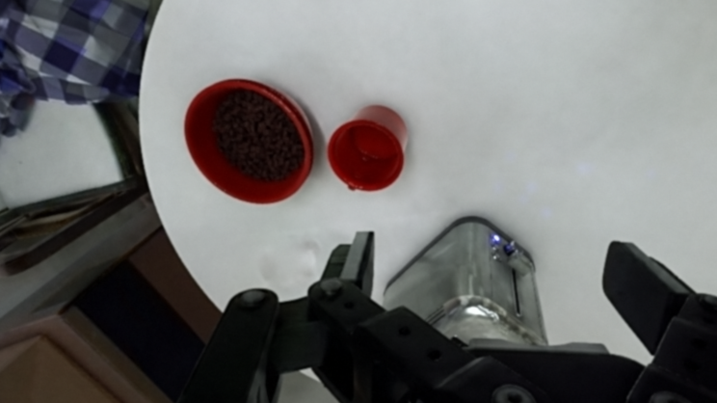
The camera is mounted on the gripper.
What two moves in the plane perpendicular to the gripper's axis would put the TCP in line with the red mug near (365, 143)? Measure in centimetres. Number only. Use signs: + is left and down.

[9.6, 4.8]

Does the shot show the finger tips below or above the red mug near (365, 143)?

below

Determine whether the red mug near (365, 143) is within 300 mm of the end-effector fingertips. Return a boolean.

false

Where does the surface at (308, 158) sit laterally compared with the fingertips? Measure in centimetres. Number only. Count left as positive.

16.0

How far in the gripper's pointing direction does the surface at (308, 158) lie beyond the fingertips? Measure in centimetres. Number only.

35.3

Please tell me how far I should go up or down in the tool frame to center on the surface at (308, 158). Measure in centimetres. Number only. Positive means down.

5.5

